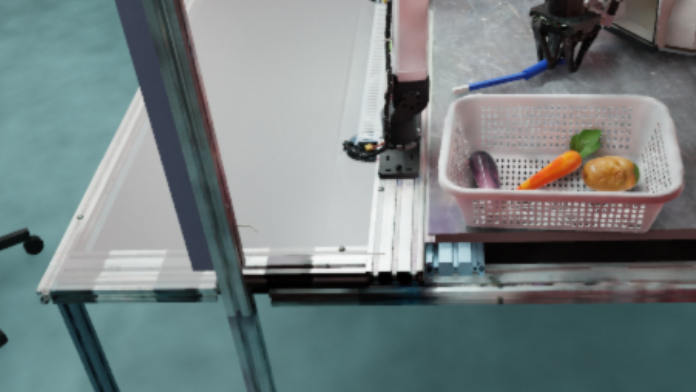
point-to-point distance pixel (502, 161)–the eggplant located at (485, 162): 0.08 metres
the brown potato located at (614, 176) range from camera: 1.37 metres
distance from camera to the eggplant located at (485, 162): 1.44 metres
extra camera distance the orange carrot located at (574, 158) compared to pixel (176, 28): 0.37 metres
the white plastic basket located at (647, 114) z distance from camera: 1.43 metres
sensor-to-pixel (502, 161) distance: 1.51 metres
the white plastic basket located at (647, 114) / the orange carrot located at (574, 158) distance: 0.14 metres
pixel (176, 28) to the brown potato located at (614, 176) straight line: 0.72 metres
